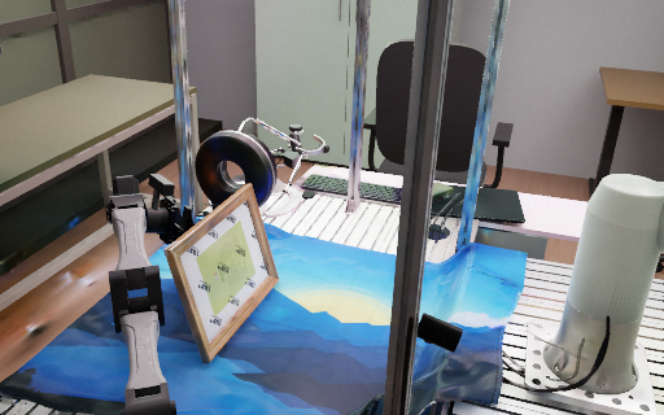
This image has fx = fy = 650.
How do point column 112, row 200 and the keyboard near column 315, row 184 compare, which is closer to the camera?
point column 112, row 200
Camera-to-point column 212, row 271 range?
4.5 ft
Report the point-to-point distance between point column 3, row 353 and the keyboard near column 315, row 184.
4.6 ft
